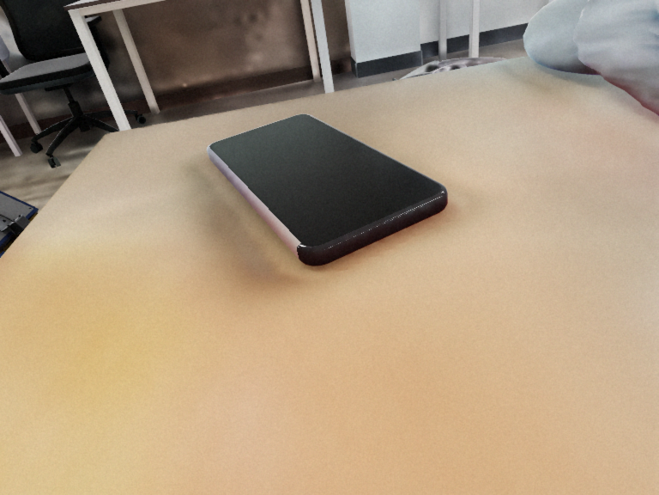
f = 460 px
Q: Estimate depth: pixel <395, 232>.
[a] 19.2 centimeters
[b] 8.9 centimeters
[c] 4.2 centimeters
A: a
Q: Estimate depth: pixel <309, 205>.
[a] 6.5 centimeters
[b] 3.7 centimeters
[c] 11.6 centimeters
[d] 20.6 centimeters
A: d
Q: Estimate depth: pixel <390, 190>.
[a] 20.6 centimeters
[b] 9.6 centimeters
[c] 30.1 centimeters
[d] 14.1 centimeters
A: a
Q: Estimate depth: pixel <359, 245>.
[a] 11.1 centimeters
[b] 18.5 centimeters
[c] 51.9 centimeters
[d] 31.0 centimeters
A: b
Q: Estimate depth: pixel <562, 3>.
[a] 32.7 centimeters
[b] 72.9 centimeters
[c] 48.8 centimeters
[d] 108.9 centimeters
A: a
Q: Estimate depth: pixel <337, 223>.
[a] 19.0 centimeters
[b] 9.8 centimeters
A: a
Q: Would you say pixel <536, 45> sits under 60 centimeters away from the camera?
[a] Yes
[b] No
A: a
